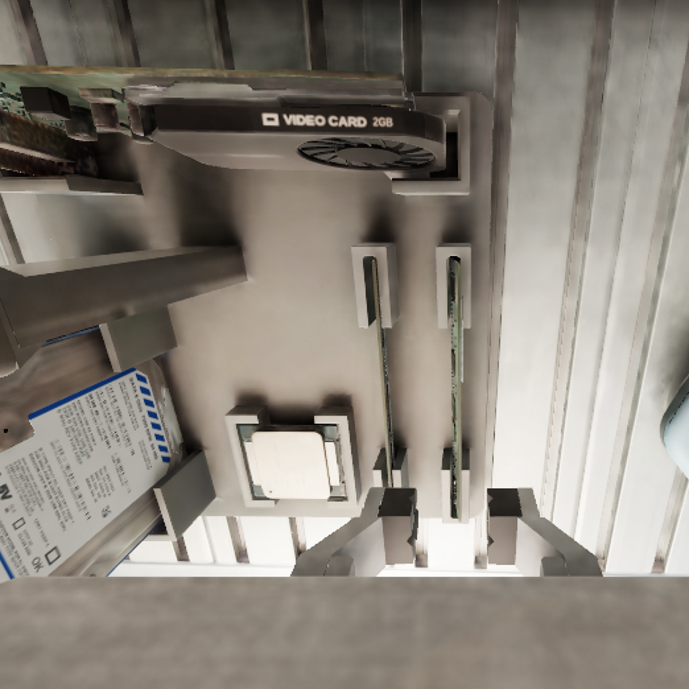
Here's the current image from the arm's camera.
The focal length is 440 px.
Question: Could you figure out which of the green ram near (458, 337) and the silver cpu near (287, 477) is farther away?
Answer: silver cpu

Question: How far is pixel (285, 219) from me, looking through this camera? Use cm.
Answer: 23.2

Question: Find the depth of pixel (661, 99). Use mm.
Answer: 177

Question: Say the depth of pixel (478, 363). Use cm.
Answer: 22.1

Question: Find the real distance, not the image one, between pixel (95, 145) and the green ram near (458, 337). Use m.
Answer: 0.181

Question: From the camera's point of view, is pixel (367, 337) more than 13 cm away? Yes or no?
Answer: yes

